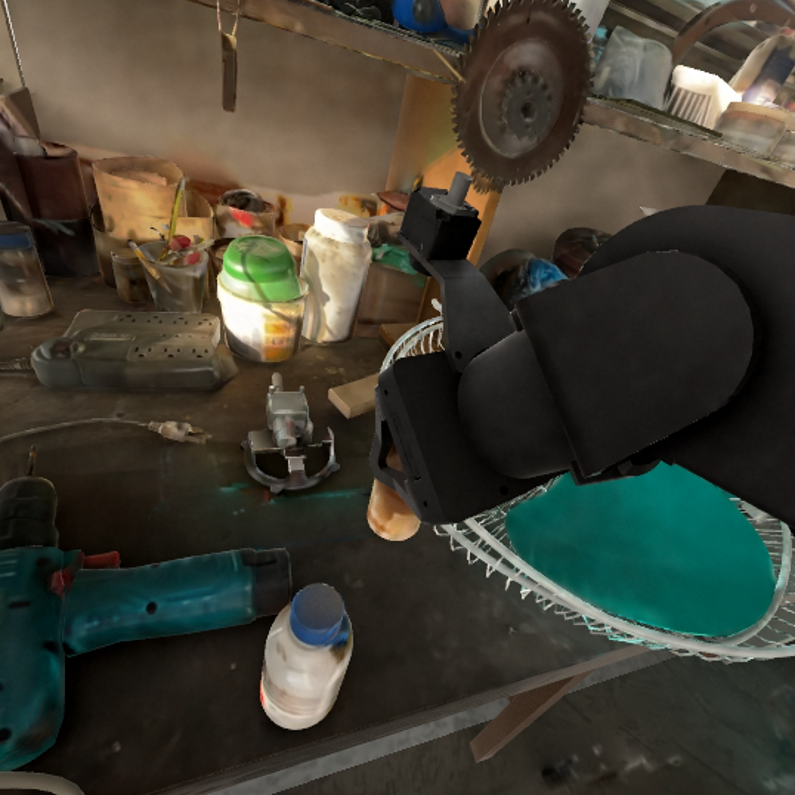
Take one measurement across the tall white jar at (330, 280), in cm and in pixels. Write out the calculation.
Physical size ≈ 14.1 cm
Endpoints: (317, 341), (339, 241)
Size in the image = √((339 - 317)² + (341 - 241)²) = 102 px
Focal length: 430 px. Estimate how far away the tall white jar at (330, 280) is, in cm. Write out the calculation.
Depth = focal length · physical size / size in the image = 430 · 14.1 / 102 = 59.4 cm
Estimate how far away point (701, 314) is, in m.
0.087
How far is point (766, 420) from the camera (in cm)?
8.9
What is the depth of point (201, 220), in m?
0.606
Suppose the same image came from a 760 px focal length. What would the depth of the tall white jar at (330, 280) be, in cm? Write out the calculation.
Depth = focal length · physical size / size in the image = 760 · 14.1 / 102 = 105.1 cm
